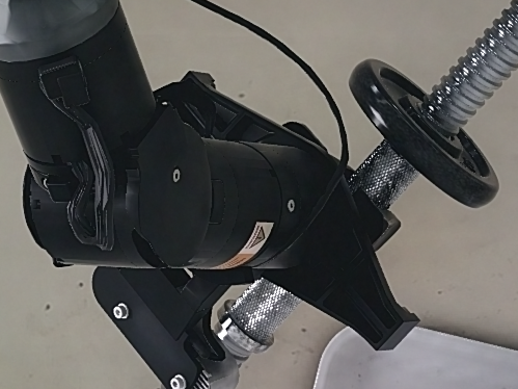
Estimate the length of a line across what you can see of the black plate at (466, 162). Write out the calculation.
Real size ≈ 9.3 cm
Edge pixels: (356, 65), (492, 201)
Apparent size = √((492 - 356)² + (201 - 65)²) = 192 px
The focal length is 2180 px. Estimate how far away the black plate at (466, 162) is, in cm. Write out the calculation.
Distance = focal length · real size / apparent size = 2180 · 9.3 / 192 = 105.6 cm
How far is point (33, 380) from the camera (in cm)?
120.7
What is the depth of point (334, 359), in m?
1.185
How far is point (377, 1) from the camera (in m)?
1.206
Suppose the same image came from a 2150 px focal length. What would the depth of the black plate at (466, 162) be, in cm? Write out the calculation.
Distance = focal length · real size / apparent size = 2150 · 9.3 / 192 = 104.1 cm
